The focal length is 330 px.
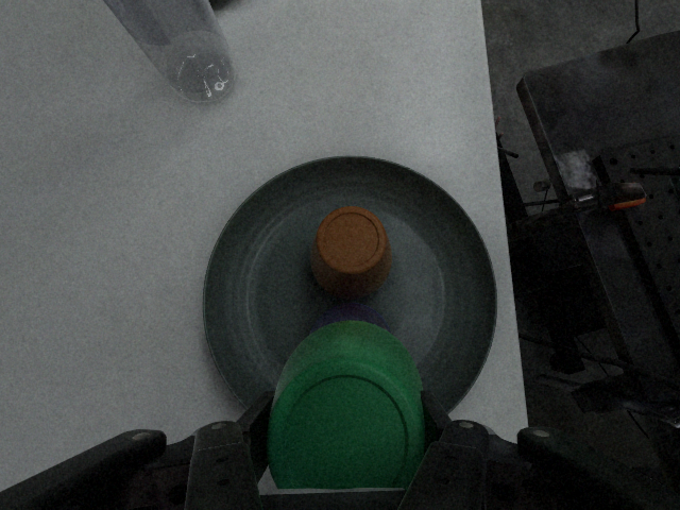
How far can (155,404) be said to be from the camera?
306mm

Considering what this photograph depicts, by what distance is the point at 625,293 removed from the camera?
0.345 m

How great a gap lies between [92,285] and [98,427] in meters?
0.126

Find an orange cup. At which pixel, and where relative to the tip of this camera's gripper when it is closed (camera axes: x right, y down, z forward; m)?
(353,234), offset (0.006, -0.083, 0.100)

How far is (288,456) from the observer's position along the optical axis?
107mm

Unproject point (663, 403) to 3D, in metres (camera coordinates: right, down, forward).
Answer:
(0.318, 0.145, 0.307)

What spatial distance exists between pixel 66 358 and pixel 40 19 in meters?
0.369

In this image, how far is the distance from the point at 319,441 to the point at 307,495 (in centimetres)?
4.2

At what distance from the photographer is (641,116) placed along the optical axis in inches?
15.15

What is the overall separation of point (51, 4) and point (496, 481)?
1.909ft

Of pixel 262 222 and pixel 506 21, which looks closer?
pixel 262 222

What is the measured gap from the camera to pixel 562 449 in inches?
3.04

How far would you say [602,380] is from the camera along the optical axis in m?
0.393

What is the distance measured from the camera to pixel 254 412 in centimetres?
11.5

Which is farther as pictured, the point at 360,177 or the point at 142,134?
the point at 142,134

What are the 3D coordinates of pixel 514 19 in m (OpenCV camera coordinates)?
(0.749, -1.003, 1.375)

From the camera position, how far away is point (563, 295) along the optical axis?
0.939 meters

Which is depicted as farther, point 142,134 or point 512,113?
point 512,113
